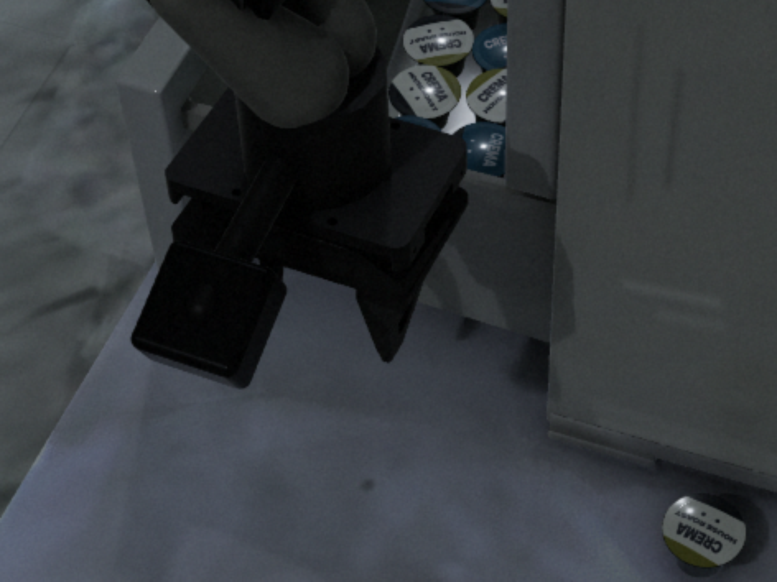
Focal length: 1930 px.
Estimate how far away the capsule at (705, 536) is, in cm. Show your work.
Real size ≈ 3.8 cm
Edge pixels: (673, 504), (730, 561)
Apparent size = √((730 − 673)² + (561 − 504)²) = 81 px
Depth = focal length × real size ÷ apparent size = 1930 × 3.8 ÷ 81 = 90.5 cm
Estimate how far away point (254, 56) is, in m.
0.67
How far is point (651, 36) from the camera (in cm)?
72.6
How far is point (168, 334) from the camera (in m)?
0.68
